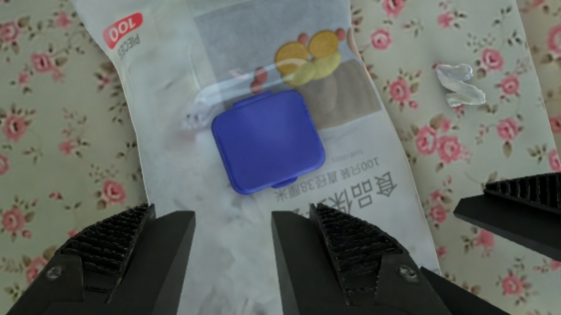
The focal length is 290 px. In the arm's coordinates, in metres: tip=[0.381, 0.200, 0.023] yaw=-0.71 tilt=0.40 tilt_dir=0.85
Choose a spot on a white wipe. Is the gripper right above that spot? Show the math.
White wipe: pixel (446, 75)
Going straight down, the gripper lands at: (235, 204)
Offset right in the image ≈ 0.172 m
Offset up in the image ≈ 0.103 m
Image right, in the arm's axes = (cos(yaw), sin(yaw)) = (cos(-0.71), sin(-0.71)) = (0.758, -0.652)
Image up, in the arm's axes = (-sin(yaw), cos(yaw)) = (0.652, 0.758)
Move = offset right × image right + offset up × image up = 0.172 × (0.758, -0.652) + 0.103 × (0.652, 0.758) = (0.198, -0.034) m
New position = tip + move = (0.381, 0.200) + (0.198, -0.034) = (0.579, 0.166) m
Distance to move = √(0.198² + (-0.034)²) = 0.201 m
Lined up (within 0.02 m)? 0.201 ≥ 0.02, so no
